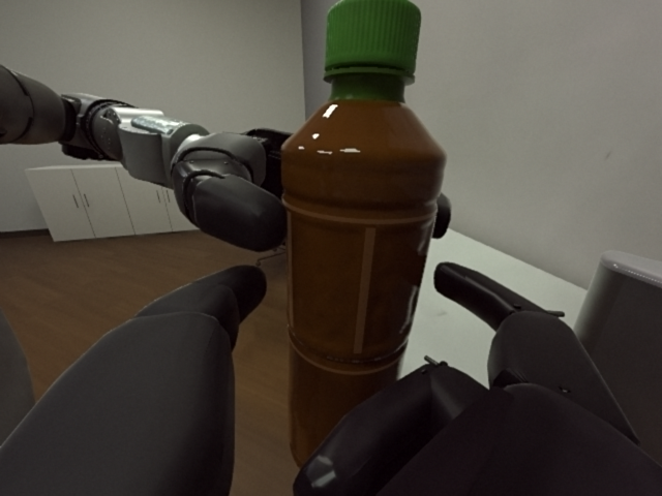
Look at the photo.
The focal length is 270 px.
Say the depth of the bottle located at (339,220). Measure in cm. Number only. 8
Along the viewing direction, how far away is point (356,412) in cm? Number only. 8
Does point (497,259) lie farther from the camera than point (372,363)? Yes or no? Yes.
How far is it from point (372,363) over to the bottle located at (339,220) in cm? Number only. 6
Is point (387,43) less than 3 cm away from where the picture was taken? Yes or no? No.
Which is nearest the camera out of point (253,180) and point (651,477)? point (651,477)
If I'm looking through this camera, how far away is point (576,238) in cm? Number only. 64
